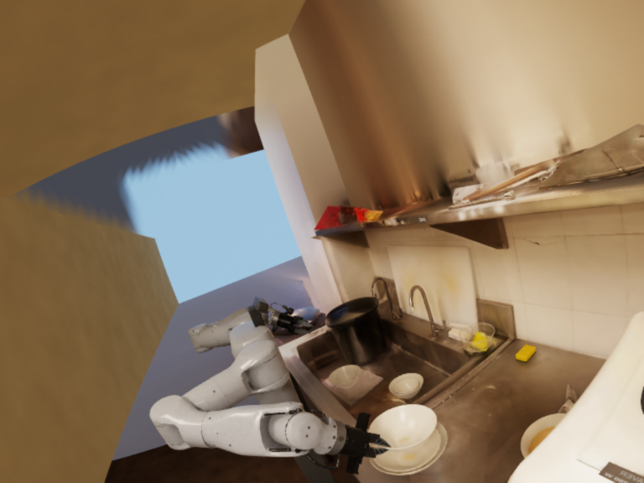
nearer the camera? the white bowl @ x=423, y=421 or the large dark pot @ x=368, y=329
white bowl
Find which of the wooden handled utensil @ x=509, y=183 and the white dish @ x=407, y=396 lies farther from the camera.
white dish
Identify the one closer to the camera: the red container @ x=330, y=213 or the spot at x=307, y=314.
red container @ x=330, y=213
